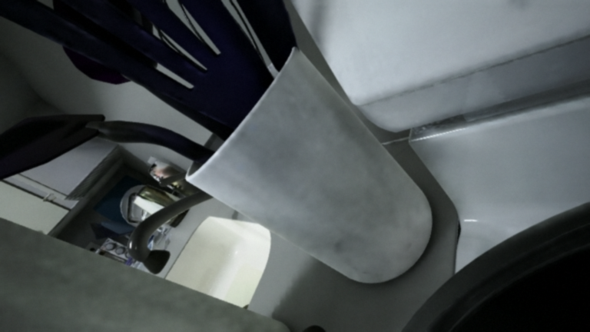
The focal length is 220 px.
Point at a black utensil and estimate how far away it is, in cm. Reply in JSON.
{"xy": [34, 146], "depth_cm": 15.5}
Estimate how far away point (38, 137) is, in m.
0.16
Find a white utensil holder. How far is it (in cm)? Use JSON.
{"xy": [296, 166], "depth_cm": 12.2}
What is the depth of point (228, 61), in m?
0.11
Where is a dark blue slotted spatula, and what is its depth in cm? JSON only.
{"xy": [245, 67], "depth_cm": 11.1}
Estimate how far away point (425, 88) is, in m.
0.10
